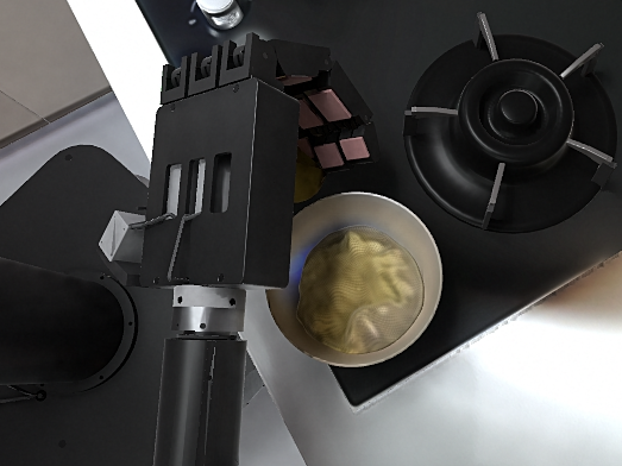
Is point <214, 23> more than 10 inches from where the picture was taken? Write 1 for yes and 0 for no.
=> 1
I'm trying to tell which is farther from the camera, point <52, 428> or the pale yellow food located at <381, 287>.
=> Point <52, 428>.
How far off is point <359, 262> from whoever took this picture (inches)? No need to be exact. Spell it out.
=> Eighteen inches.
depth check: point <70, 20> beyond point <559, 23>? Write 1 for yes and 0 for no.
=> 1
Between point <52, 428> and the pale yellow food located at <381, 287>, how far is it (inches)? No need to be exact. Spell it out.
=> Twenty-nine inches.
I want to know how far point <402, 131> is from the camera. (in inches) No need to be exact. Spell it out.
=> Twenty-one inches.
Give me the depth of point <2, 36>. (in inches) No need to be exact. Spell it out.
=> Forty-nine inches.
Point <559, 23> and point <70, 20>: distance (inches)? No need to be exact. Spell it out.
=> Forty-three inches.
